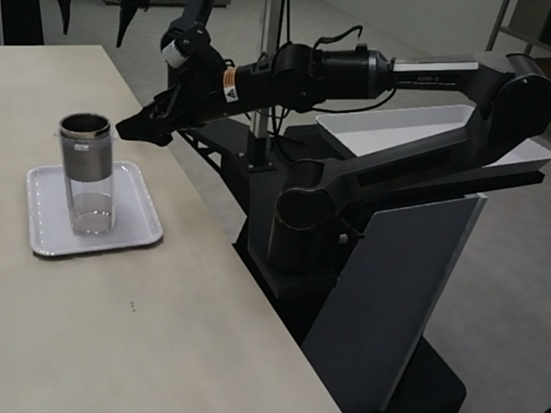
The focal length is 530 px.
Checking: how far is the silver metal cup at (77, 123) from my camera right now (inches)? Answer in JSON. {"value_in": 30.9}
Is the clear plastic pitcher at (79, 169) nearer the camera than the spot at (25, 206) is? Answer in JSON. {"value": true}
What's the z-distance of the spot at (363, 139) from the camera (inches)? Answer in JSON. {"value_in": 48.4}
